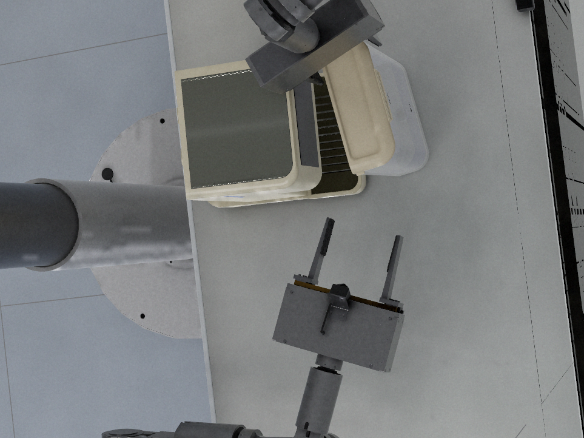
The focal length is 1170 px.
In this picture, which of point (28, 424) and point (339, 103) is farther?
point (28, 424)

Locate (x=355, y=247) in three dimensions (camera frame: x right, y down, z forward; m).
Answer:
(0.101, 0.046, 1.859)

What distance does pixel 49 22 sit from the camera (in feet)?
9.727

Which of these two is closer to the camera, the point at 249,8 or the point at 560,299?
the point at 249,8

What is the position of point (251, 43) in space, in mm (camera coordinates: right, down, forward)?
(-67, -287, 1914)

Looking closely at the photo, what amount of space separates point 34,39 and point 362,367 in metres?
1.529

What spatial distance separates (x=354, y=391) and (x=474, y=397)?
0.630 ft

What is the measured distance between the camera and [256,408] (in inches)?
75.37

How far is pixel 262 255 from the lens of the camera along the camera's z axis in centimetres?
190.9

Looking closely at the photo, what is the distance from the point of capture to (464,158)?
180.3 centimetres

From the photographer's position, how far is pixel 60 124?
2956 millimetres

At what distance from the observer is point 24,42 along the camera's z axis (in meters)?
2.988

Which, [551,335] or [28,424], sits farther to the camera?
[28,424]

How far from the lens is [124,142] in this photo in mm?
2596

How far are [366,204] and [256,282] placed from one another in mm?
225

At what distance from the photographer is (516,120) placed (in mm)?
1776

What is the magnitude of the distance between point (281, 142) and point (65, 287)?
58.79 inches
